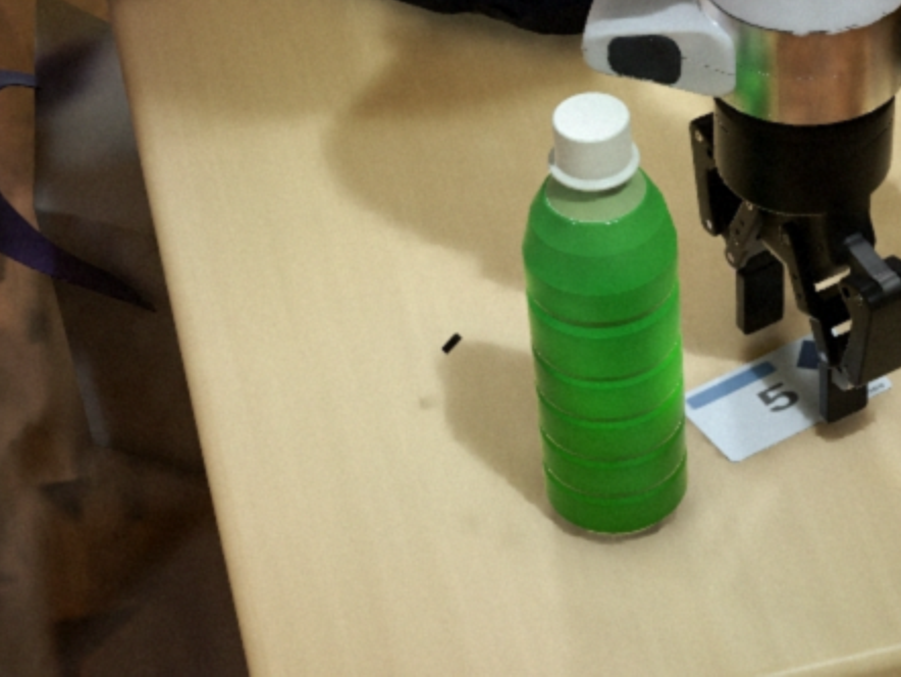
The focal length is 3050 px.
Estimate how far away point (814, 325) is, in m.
1.298
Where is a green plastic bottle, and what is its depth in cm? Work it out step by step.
Location: (630, 382)
Edges: (532, 358), (682, 347)
Size in pixels = sqrt((682 - 532)^2 + (358 - 347)^2) = 150 px
Real size: about 6.2 cm
Depth = focal length * real size / size in pixels = 3050 * 6.2 / 150 = 126.1 cm
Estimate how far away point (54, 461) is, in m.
1.980
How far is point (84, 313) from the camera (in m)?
1.895
